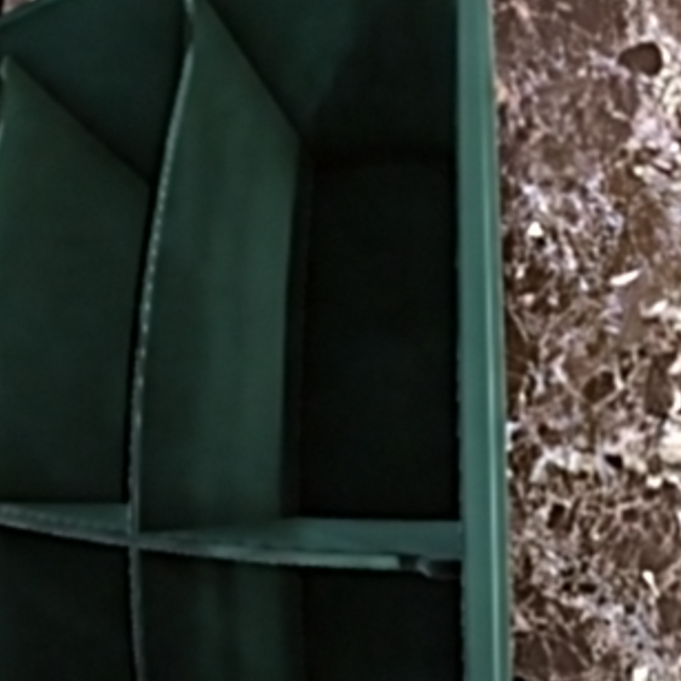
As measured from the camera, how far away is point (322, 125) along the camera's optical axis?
0.547 ft

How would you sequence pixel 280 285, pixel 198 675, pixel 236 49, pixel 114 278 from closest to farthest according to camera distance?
pixel 198 675, pixel 236 49, pixel 280 285, pixel 114 278

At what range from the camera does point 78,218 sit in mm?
171

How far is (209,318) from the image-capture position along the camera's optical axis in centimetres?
12.8

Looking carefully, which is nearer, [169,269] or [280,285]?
[169,269]

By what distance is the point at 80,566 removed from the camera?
0.162 meters

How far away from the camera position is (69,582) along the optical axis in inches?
6.15

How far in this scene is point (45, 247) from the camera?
0.520 ft

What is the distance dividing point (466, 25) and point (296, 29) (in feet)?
0.208

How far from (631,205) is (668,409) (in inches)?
2.54

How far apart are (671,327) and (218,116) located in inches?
5.32

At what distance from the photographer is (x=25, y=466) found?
0.148 meters

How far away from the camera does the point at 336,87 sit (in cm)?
15.1

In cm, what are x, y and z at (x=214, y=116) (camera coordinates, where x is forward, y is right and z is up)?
(12.9, -2.9, 4.8)

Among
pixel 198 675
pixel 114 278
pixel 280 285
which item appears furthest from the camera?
pixel 114 278

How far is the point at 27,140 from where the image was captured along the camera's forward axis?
15.0cm

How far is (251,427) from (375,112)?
8.7cm

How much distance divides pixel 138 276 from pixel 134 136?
4.5 centimetres

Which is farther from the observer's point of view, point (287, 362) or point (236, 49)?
point (287, 362)

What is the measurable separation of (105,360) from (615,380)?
150 mm

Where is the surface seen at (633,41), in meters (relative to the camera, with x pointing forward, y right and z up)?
(0.187, 0.099, 0.108)

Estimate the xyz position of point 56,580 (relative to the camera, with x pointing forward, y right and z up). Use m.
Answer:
(0.152, -0.080, -0.063)

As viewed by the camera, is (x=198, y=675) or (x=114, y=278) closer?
(x=198, y=675)
